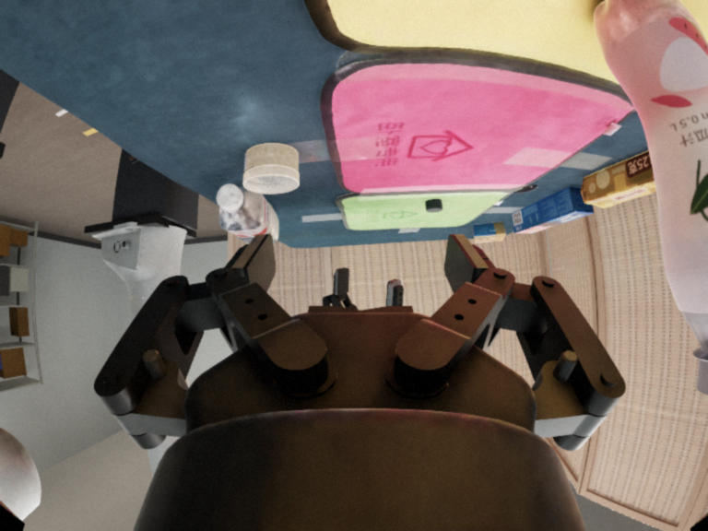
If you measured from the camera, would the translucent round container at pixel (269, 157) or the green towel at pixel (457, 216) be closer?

The translucent round container.

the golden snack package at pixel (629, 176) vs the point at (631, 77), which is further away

The golden snack package at pixel (629, 176).

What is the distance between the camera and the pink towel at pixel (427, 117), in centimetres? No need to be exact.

~25 centimetres.

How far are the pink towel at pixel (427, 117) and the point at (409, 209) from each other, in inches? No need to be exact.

~13 inches.

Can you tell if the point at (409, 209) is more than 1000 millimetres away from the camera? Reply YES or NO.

NO.

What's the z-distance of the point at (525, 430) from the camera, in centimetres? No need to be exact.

~3 centimetres.

